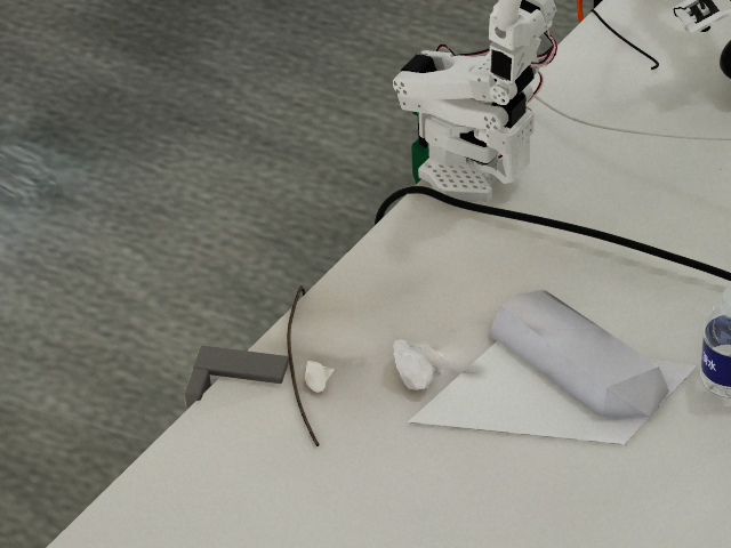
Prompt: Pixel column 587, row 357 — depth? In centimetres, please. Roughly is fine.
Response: Close to 241 centimeters.

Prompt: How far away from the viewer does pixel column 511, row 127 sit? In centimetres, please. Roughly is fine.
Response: The depth is 257 centimeters.

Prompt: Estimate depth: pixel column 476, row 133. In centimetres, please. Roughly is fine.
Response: Depth: 262 centimeters.

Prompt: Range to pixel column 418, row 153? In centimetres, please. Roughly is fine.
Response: Around 276 centimeters.

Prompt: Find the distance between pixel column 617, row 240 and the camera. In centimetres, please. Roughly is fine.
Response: Its depth is about 255 centimeters.

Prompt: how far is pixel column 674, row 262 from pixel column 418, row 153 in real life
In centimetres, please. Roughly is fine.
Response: approx 37 centimeters

